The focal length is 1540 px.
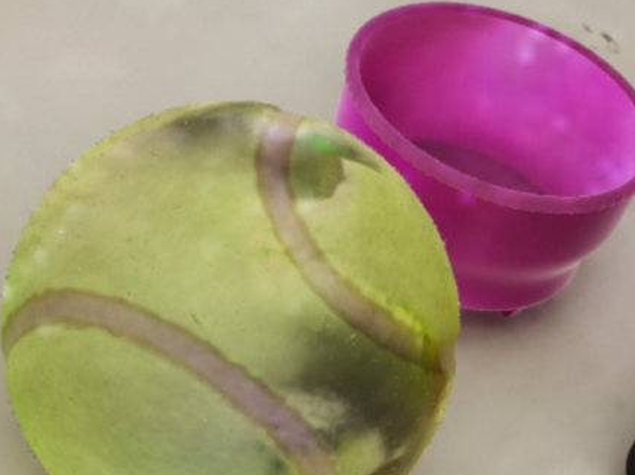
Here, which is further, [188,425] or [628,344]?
[628,344]

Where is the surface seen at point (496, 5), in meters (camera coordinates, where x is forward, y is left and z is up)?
(0.364, -0.043, 0.055)

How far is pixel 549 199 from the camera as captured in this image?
0.250 meters

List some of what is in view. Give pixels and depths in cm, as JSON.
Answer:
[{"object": "yellow-green tennis ball", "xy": [194, 419], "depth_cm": 18.6}]

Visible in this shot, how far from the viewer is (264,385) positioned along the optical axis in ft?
0.609

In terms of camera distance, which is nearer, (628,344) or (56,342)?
(56,342)

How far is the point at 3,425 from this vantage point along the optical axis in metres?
0.234

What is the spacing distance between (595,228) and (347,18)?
10.4cm

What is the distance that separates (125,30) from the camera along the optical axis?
31.8 cm

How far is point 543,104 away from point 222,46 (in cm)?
7.0

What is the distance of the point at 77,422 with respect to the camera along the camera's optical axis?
0.631ft

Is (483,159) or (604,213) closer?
(604,213)

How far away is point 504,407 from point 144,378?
0.094 metres

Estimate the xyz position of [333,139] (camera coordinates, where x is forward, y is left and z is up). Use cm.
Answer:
(20.3, -0.2, 1.3)

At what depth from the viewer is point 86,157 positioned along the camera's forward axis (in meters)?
0.207

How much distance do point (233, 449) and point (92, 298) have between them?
0.083ft

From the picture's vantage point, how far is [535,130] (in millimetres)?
299

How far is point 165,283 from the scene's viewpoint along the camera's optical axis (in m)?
0.186
